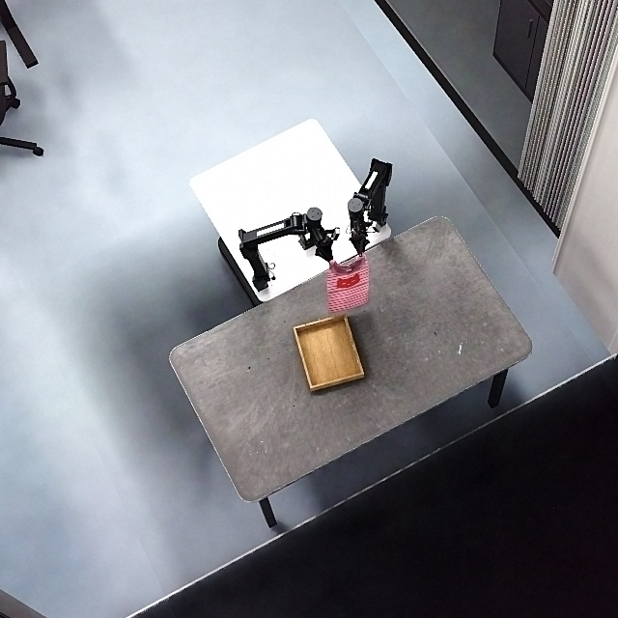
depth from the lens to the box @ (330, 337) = 475 centimetres
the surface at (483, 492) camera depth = 520 centimetres
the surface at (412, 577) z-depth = 505 centimetres
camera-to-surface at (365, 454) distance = 531 centimetres
